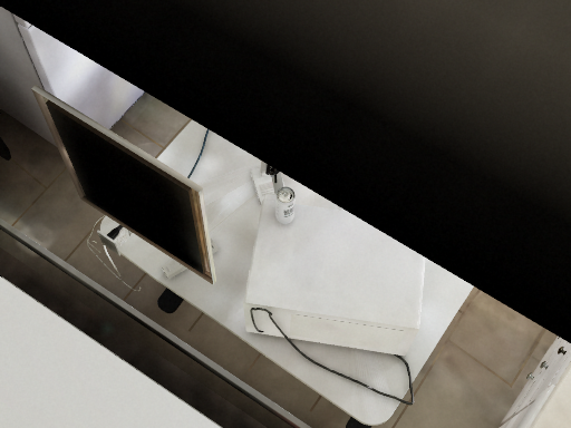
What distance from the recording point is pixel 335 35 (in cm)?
108.1

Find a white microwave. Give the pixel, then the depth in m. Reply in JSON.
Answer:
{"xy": [305, 284], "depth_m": 2.517}

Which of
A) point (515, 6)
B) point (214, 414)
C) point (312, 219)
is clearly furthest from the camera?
point (214, 414)

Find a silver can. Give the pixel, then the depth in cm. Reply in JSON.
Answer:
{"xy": [287, 212], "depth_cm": 251.7}

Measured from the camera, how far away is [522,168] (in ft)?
3.288

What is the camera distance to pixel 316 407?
3415 millimetres

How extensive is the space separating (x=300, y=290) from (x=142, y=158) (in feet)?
2.655

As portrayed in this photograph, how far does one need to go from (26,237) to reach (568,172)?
3.001 meters

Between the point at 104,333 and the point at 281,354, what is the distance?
1.099 metres

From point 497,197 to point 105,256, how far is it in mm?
2900

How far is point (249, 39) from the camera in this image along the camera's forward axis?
107.6 cm

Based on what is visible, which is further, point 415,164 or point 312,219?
point 312,219

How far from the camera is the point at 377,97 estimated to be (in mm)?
1042

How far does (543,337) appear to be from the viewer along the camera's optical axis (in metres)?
3.557

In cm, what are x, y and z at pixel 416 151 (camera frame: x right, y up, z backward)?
(16.0, 7.7, -101.0)

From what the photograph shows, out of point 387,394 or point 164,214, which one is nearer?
point 164,214

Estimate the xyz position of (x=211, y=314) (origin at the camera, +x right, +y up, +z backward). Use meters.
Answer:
(-0.250, -0.340, -2.793)

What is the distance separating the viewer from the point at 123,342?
351.7cm

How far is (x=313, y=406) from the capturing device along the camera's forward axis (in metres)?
3.417
